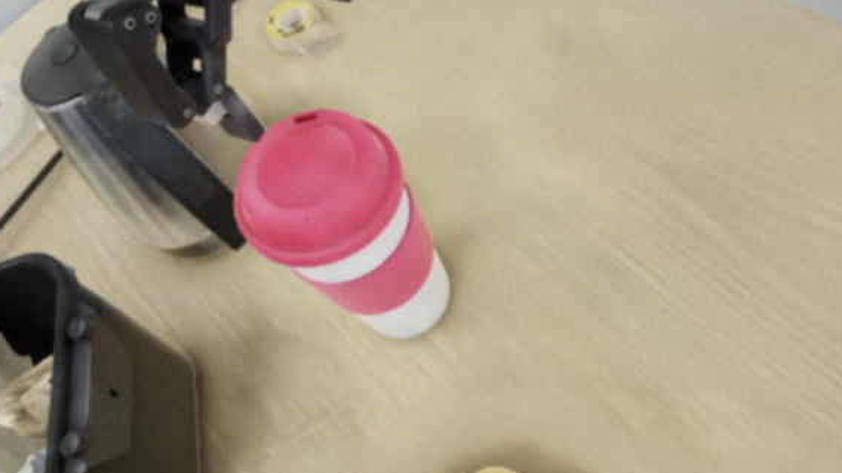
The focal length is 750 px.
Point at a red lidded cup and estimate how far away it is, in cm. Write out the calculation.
Location: (315, 200)
Opposite edges: (236, 188), (402, 188)
Size in pixels = 402 - 236 = 166 px
True size: about 8.9 cm
Depth = focal length * true size / size in pixels = 750 * 8.9 / 166 = 40.2 cm
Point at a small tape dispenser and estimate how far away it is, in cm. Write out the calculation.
Location: (288, 42)
Opposite edges: (278, 50), (318, 14)
Size in pixels = sqrt((318 - 278)^2 + (50 - 14)^2) = 54 px
True size: about 5.2 cm
Depth = focal length * true size / size in pixels = 750 * 5.2 / 54 = 72.2 cm
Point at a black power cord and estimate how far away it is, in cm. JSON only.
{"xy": [15, 208], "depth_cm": 69.5}
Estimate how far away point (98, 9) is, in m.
0.280
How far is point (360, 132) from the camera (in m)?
0.404
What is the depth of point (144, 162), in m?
0.464
